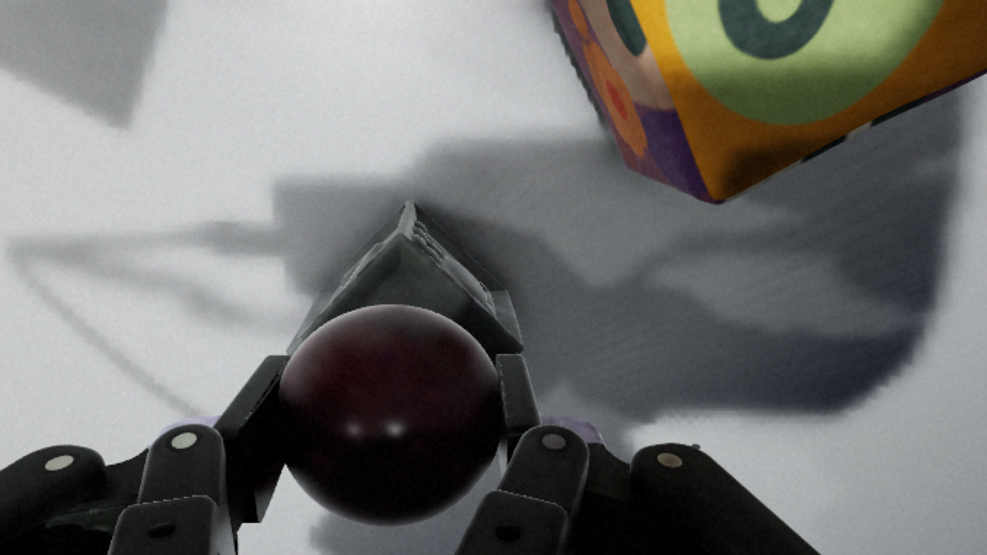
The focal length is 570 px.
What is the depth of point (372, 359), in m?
0.11
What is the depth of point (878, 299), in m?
0.23
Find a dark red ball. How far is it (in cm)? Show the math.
Location: (388, 391)
Edges: (389, 304), (389, 526)
Span in the image = 526 - 304 = 222 px
Real span ≈ 4.7 cm
Depth = focal length × real span / span in the image = 570 × 4.7 / 222 = 12.1 cm
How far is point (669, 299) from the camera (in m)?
0.23
